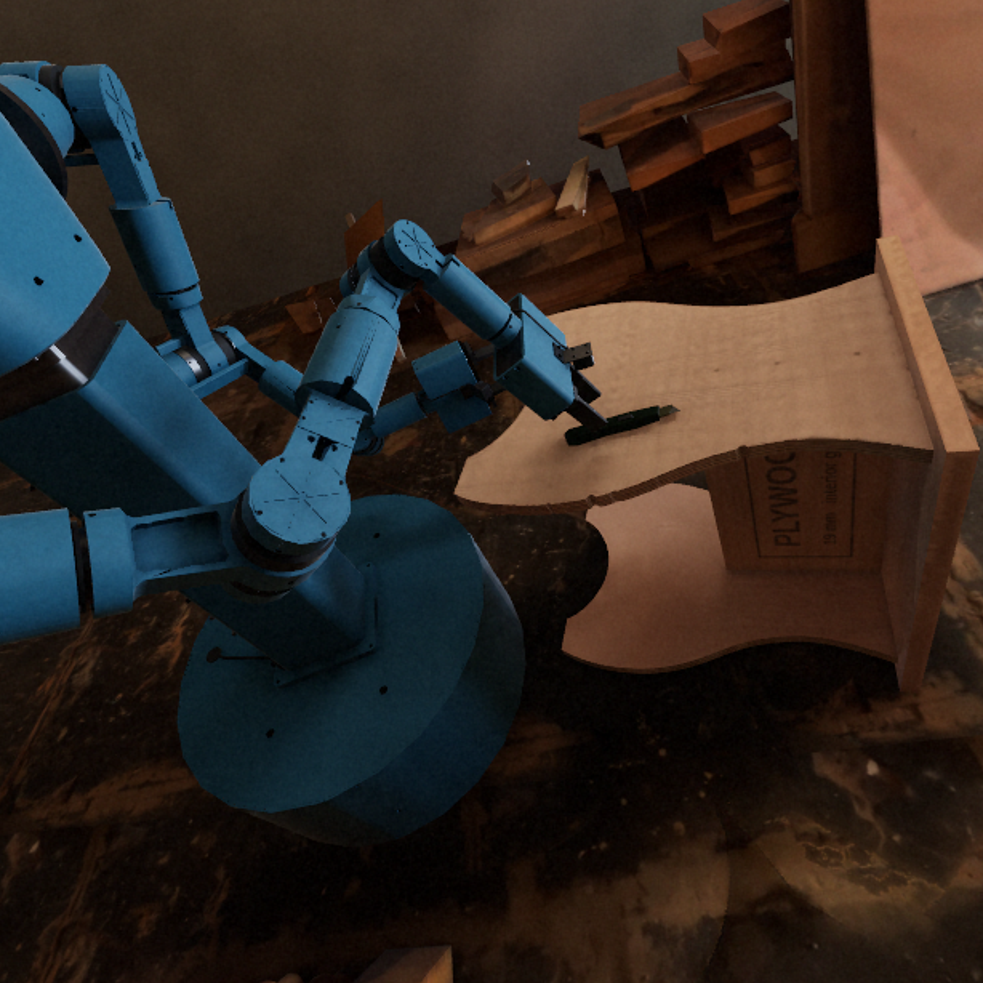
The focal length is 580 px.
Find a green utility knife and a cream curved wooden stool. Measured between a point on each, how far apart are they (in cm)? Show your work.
Green utility knife: at (613, 423), depth: about 76.2 cm
Cream curved wooden stool: at (780, 415), depth: about 69.4 cm
Difference in the image plane: about 18.8 cm
Depth difference = 76.2 - 69.4 = 6.8 cm
Total distance = sqrt(difference in the image plane^2 + depth difference^2) = sqrt(18.8^2 + 6.8^2) = 20.0 cm
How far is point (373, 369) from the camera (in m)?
0.508
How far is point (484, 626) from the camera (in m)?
0.918
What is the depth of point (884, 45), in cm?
124.7
